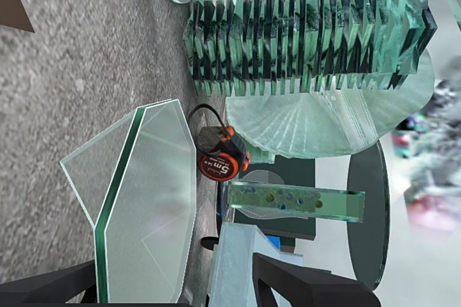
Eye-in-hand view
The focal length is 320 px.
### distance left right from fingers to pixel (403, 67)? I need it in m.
Just about 0.227 m to the right.

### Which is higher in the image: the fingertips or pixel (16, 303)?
The fingertips are higher in the image.

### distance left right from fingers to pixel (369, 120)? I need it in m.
Just about 0.270 m to the right.

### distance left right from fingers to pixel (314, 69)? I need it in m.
Just about 0.142 m to the right.

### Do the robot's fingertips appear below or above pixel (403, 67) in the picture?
The robot's fingertips appear below pixel (403, 67) in the picture.

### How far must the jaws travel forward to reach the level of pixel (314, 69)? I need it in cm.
Approximately 20.7 cm.

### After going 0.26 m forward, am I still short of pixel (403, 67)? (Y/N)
N

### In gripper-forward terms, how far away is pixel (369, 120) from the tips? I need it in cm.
Around 32.1 cm to go.

